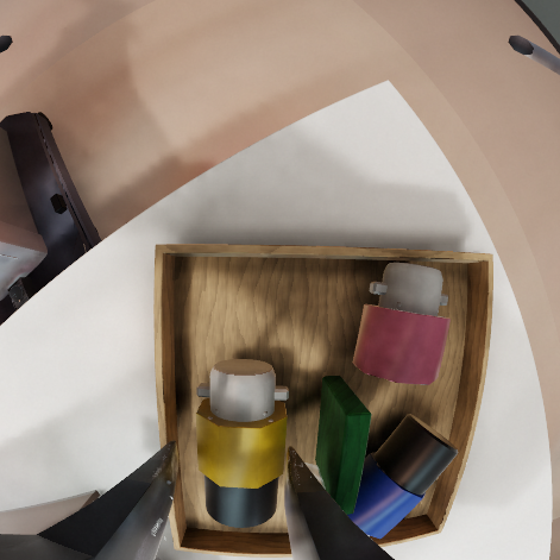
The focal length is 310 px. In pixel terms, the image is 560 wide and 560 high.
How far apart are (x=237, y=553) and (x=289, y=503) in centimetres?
6.6

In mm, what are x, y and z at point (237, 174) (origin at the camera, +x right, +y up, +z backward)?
(-17, 43, -119)

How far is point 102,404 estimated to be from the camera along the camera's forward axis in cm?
11.5

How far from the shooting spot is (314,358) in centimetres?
11.6

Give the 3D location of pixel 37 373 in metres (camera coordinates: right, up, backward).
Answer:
(-0.117, -0.047, -0.113)

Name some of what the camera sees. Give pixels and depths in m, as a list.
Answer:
- dust plug (407, 323): 0.088 m
- yellow eyepiece (246, 406): 0.089 m

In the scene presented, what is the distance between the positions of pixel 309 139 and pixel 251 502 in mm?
140

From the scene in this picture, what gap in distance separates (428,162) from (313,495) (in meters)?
0.136

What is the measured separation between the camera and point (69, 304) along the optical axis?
0.114 m

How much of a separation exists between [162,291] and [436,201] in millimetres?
119

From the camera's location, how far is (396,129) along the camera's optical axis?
123 millimetres

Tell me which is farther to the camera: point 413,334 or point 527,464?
point 527,464

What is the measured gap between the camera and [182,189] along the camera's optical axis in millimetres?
117

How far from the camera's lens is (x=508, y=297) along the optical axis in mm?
126

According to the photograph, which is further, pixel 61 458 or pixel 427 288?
pixel 61 458

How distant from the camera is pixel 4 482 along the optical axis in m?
0.109

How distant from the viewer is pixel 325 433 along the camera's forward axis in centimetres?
10.3
